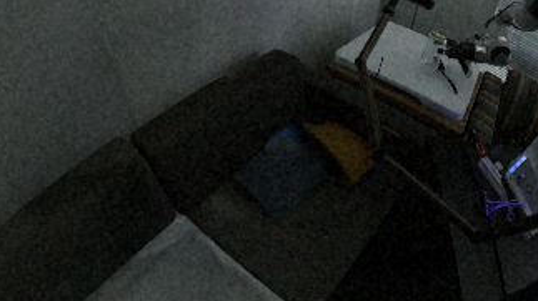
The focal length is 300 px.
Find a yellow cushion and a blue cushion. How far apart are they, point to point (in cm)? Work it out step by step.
Yellow cushion: pixel (340, 148), depth: about 99.0 cm
Blue cushion: pixel (302, 162), depth: about 102.1 cm
Difference in the image plane: about 13.7 cm
Depth difference = 102.1 - 99.0 = 3.1 cm
Total distance = sqrt(difference in the image plane^2 + depth difference^2) = sqrt(13.7^2 + 3.1^2) = 14.0 cm
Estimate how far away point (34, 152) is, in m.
0.577
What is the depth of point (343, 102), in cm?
107.2
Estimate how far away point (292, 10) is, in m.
1.151
